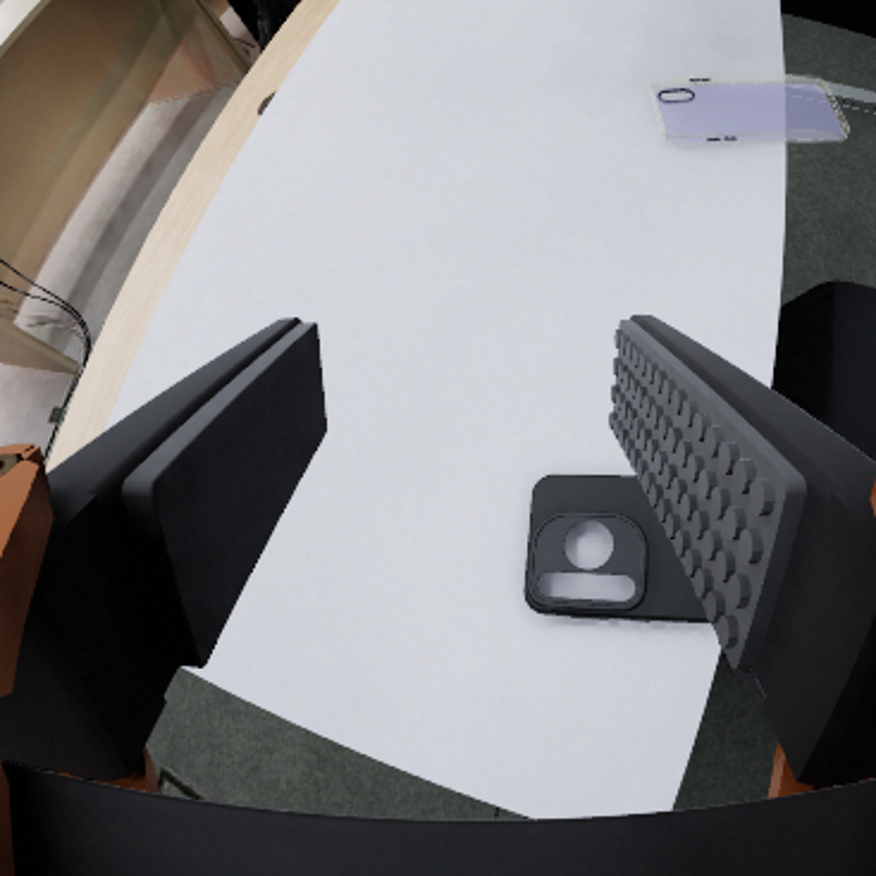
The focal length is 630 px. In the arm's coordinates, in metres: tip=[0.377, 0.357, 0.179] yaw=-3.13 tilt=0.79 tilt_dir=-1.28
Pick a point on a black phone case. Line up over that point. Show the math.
Black phone case: at (574, 502)
Spot straight below the gripper: (590, 573)
Offset right in the picture ≈ -0.008 m
Offset up in the picture ≈ 0.040 m
Picture right, in the arm's axes = (cos(yaw), sin(yaw)) = (cos(-3.13), sin(-3.13)) = (-1.000, -0.012)
Picture up, in the arm's axes = (-sin(yaw), cos(yaw)) = (0.012, -1.000)
Move = offset right * picture right + offset up * picture up = -0.008 * (-1.000, -0.012) + 0.040 * (0.012, -1.000) = (0.008, -0.040) m
New position = tip + move = (0.377, 0.357) + (0.008, -0.040) = (0.385, 0.317) m
Length of the move = sqrt(0.008^2 + (-0.040)^2) = 0.041 m
Lined up before the move (within 0.02 m)? 0.041 >= 0.02, so no
